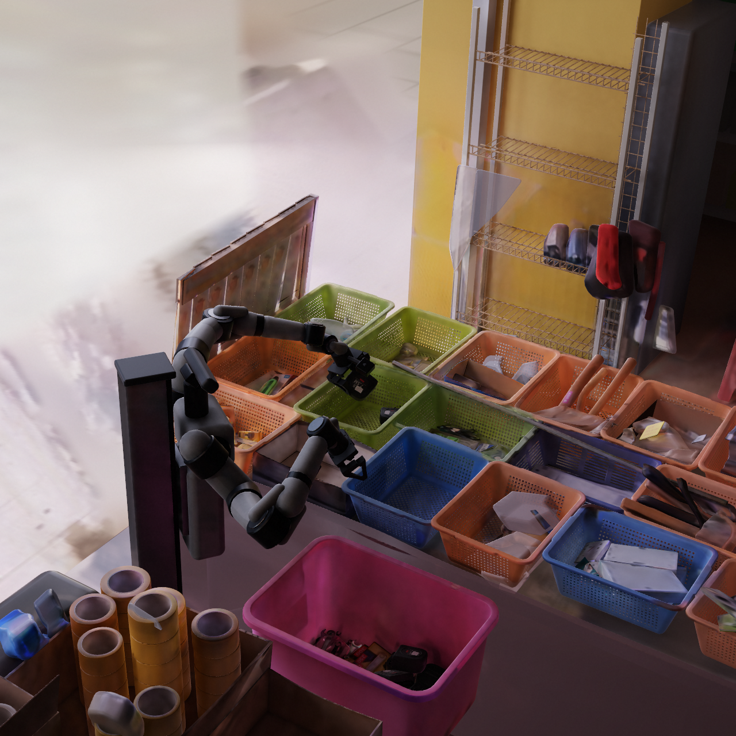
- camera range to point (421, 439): 3.62 m
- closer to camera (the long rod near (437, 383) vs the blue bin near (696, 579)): the blue bin
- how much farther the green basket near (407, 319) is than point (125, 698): 1.85 m
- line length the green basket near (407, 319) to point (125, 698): 2.09 m
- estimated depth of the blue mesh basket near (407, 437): 3.63 m
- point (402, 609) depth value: 3.34 m
